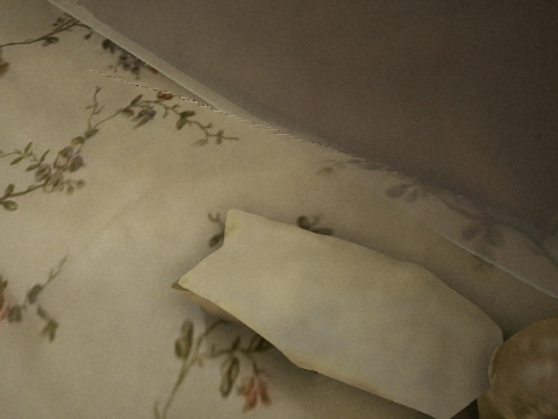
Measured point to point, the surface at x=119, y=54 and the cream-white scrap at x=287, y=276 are 18.3 cm apart.
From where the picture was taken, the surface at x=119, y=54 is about 27.6 cm away.
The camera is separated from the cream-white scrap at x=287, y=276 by 14.7 cm.
